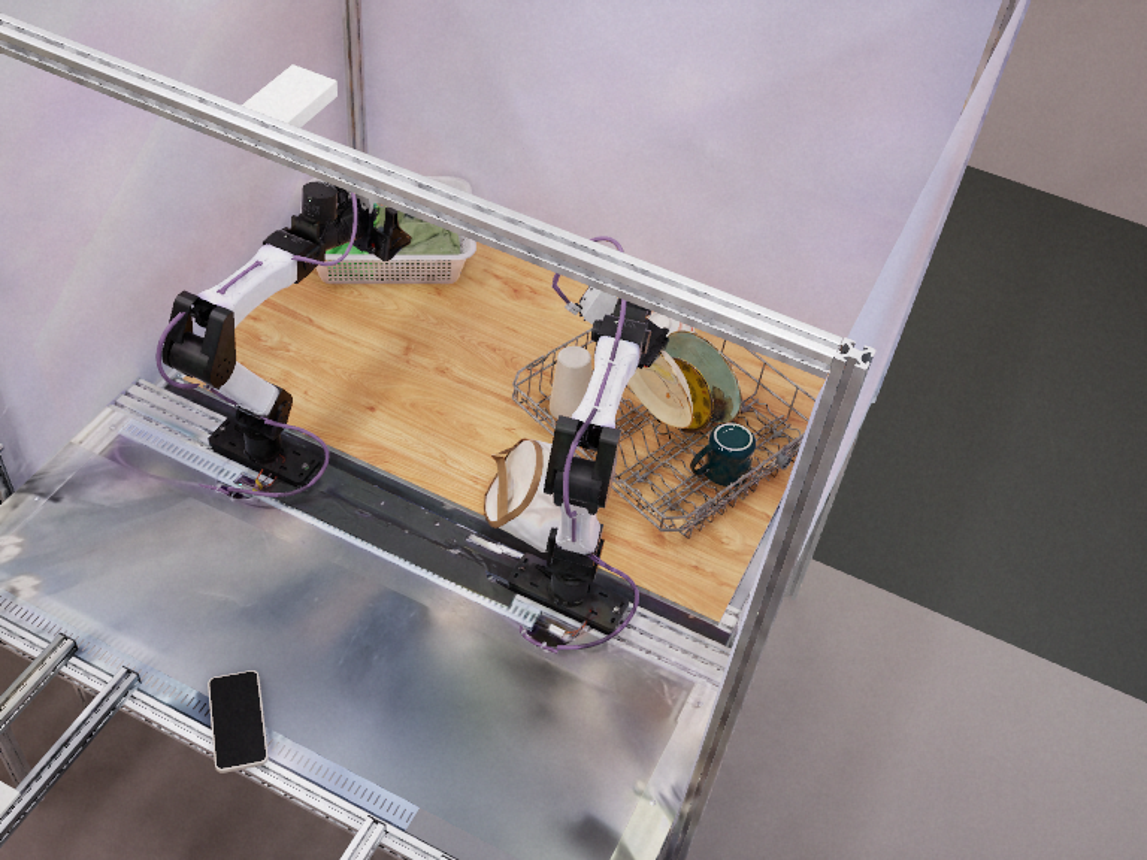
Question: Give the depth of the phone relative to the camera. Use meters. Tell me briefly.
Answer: Roughly 1.91 m.

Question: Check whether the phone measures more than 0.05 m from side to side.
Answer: Yes

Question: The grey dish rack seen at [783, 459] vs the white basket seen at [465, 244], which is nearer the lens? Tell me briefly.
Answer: The grey dish rack is closer to the camera.

